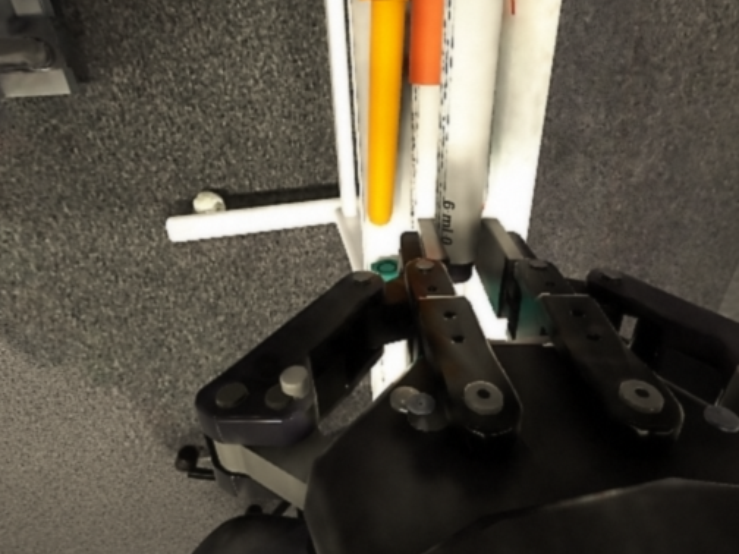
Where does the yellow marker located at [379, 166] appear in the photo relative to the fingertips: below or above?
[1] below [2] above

2

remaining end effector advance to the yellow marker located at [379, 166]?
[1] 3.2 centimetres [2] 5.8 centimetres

2

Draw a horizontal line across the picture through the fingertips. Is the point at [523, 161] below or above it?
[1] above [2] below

1

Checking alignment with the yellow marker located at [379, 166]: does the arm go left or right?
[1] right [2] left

2

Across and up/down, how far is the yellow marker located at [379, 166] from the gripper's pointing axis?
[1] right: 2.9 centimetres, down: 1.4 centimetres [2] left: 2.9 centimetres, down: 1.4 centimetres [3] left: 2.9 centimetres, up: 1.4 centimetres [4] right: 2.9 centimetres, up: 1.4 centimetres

3

